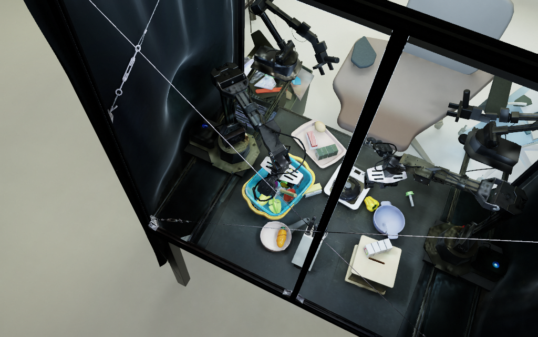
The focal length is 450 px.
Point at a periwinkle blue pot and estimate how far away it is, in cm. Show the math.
Position in the image: (393, 225)
Edges: (376, 210), (401, 230)
Apparent size = √((401 − 376)² + (230 − 210)²) = 32 px
Actual size ≈ 12.0 cm
Distance = focal length × actual size ÷ apparent size = 450 × 12.0 ÷ 32 = 168.8 cm
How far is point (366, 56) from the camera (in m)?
2.449
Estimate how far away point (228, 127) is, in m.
1.708
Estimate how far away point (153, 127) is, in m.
1.414
